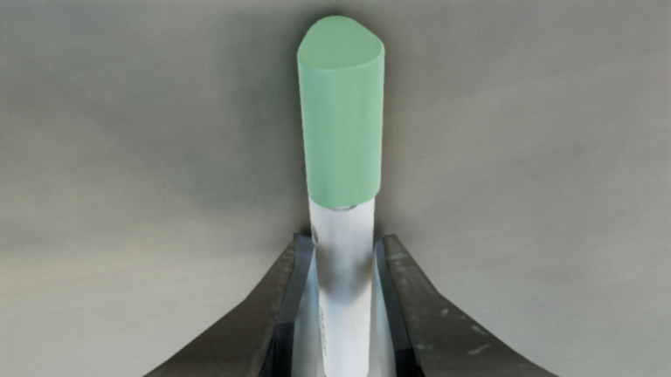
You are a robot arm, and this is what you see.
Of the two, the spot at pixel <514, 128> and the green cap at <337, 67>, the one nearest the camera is the green cap at <337, 67>.
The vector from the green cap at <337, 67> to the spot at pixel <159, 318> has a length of 4.3 inches.
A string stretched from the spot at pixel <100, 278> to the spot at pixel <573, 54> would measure 4.6 inches.
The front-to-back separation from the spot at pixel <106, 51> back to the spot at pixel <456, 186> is 1.1 inches.
